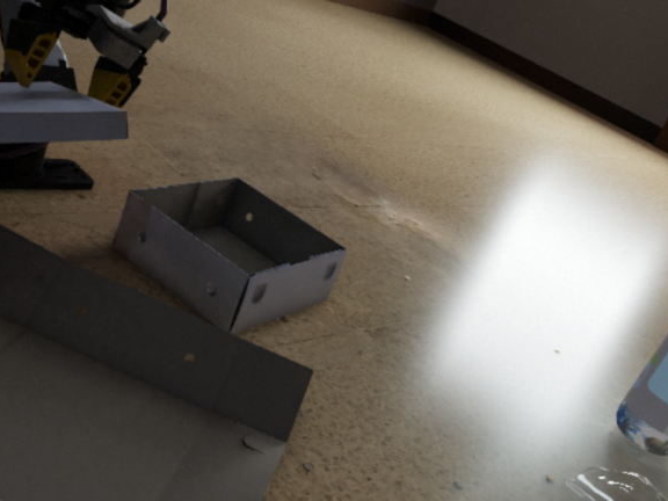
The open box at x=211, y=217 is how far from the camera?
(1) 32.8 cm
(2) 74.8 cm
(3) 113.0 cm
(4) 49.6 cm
(3)
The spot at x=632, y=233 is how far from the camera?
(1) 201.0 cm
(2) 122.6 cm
(1)
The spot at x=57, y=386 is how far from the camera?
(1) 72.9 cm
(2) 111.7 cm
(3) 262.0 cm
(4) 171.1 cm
(1)
